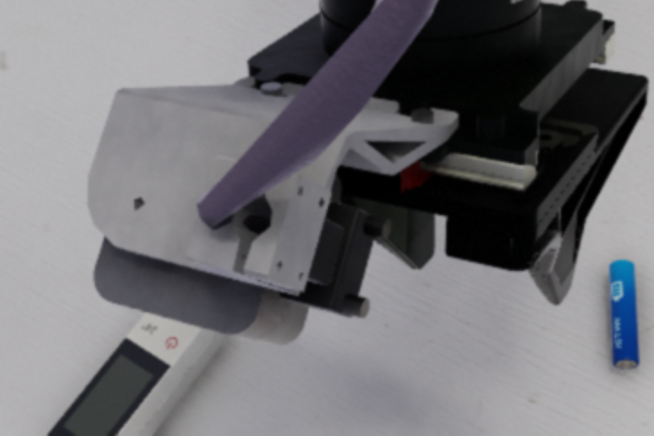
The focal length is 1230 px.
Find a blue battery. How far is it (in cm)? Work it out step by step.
Location: (626, 271)
Edges: (622, 260), (626, 369)
Apparent size = sqrt((626 - 622)^2 + (369 - 260)^2) = 109 px
Physical size: about 4.5 cm
Distance from the camera = focal length * physical size / apparent size = 1230 * 4.5 / 109 = 50.8 cm
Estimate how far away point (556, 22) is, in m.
0.331
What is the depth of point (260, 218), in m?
0.226
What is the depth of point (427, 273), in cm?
51.8
